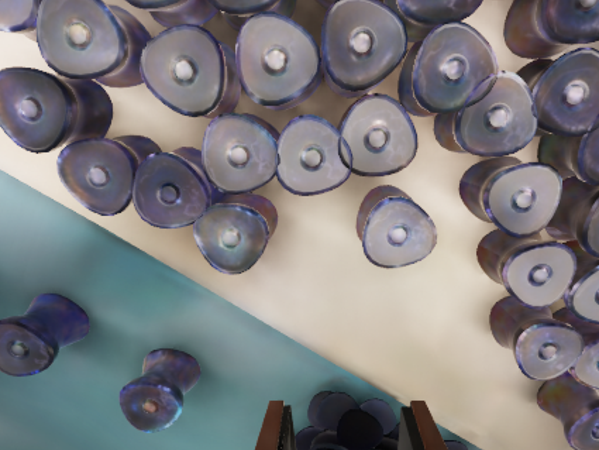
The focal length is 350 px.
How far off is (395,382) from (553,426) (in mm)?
74

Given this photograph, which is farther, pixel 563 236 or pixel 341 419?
pixel 341 419

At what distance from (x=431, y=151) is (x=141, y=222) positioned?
106 mm

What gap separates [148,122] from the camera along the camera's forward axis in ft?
0.40

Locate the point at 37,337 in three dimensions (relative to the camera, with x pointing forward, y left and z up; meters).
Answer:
(0.128, 0.090, -0.039)

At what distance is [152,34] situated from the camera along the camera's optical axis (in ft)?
0.38

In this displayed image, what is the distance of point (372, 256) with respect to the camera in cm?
10.8

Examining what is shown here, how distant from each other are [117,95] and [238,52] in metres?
0.05

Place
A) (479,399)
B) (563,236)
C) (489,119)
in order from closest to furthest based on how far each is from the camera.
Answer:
(489,119), (563,236), (479,399)

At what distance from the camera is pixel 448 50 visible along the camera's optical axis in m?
0.09

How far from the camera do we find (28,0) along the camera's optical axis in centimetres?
9.7

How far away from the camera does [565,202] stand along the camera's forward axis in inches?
4.43

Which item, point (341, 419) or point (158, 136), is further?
point (341, 419)

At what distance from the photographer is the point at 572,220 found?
0.355 ft

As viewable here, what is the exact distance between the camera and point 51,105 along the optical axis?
0.10m

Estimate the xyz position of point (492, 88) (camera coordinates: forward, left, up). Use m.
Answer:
(0.093, -0.053, 0.037)

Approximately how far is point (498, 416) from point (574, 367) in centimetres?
4.8
